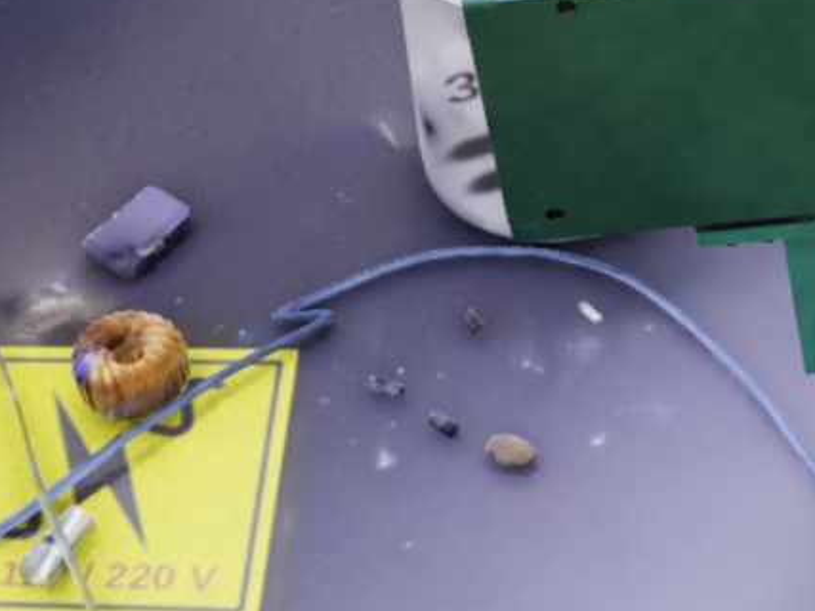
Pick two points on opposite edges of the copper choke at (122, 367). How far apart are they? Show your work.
True size ≈ 3.2 cm
Opposite edges: (74, 381), (186, 349)
Size in pixels = sqrt((186 - 74)^2 + (381 - 349)^2) = 116 px
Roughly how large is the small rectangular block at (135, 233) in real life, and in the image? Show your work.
True size ≈ 3.0 cm
Opposite edges: (101, 265), (173, 198)
Size in pixels = sqrt((173 - 101)^2 + (265 - 198)^2) = 98 px
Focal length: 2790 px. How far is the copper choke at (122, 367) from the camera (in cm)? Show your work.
Depth = focal length * true size / size in pixels = 2790 * 3.2 / 116 = 77.0 cm
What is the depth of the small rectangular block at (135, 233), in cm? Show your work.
Depth = focal length * true size / size in pixels = 2790 * 3.0 / 98 = 85.4 cm
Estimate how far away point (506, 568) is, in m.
0.73
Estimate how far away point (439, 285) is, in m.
0.80
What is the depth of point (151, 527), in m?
0.74
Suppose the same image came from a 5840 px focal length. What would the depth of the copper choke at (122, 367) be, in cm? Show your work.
Depth = focal length * true size / size in pixels = 5840 * 3.2 / 116 = 161.1 cm
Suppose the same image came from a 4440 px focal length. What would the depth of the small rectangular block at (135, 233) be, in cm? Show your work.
Depth = focal length * true size / size in pixels = 4440 * 3.0 / 98 = 135.9 cm
